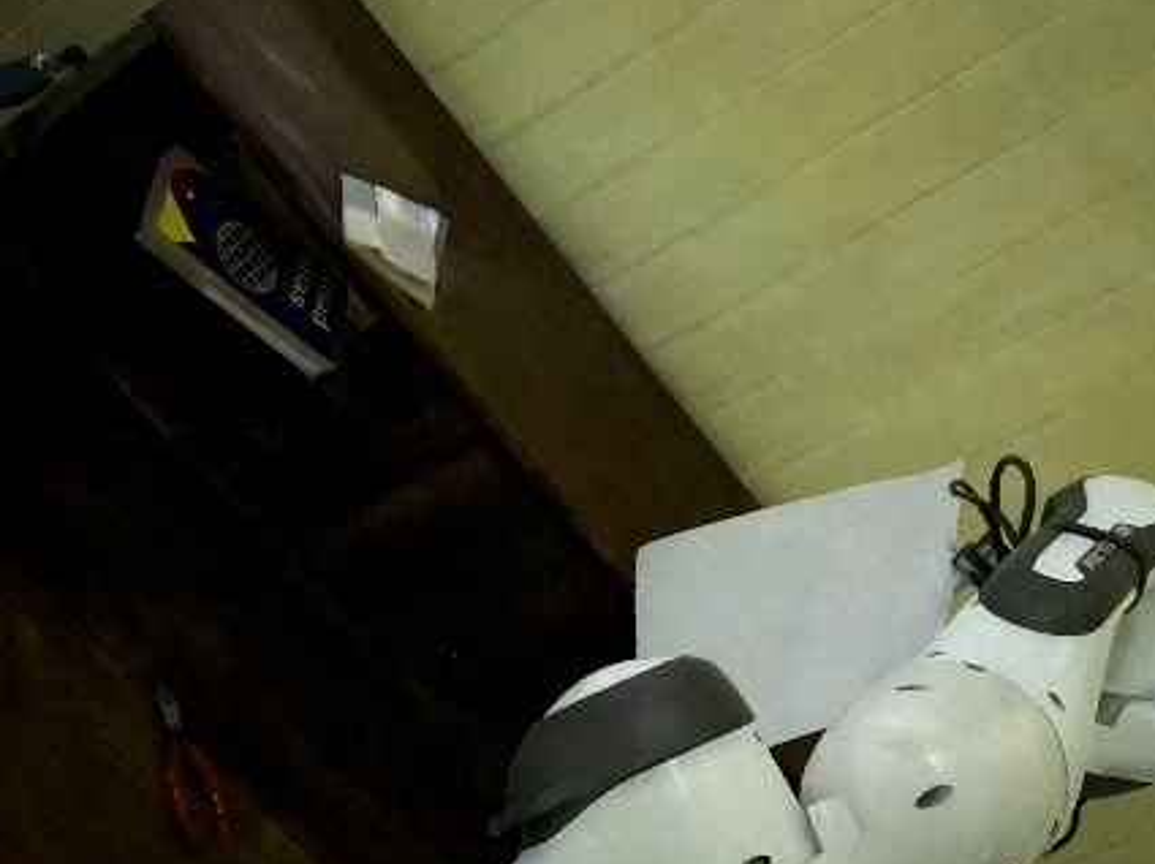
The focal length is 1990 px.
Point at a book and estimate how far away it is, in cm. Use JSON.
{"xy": [245, 248], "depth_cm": 160.0}
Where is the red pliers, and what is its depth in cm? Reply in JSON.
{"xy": [169, 707], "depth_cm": 153.5}
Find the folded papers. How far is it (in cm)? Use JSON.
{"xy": [368, 229], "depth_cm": 157.3}
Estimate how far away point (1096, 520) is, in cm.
109.4
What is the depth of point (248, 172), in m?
1.675
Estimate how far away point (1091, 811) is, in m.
2.127
